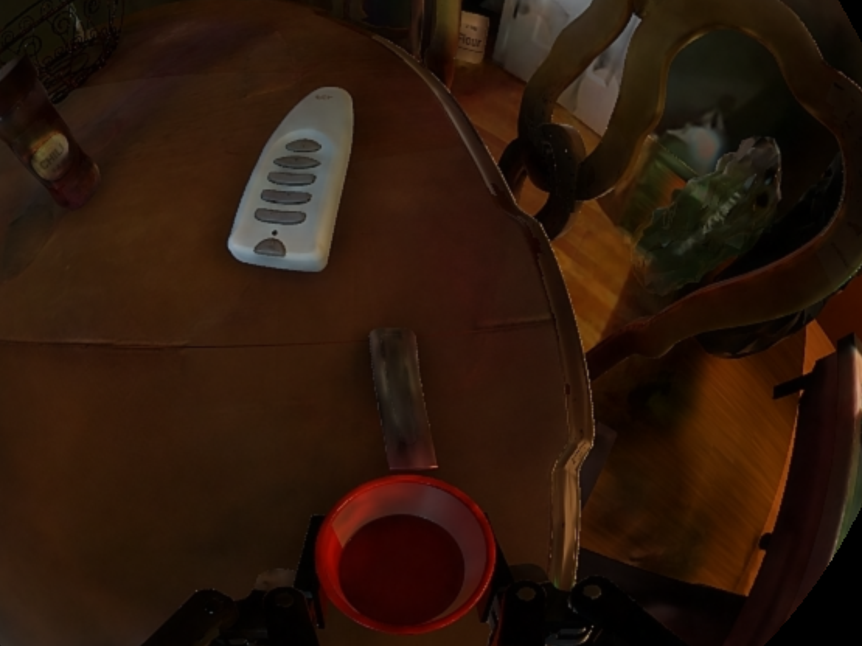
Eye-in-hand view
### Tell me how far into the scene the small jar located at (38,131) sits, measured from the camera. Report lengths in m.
0.142 m.

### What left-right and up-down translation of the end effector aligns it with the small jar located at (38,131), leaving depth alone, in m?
0.219 m left / 0.183 m up.

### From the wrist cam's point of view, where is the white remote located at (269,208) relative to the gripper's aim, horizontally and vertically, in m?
0.061 m left / 0.125 m up.

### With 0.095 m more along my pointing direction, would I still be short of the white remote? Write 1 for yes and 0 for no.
0

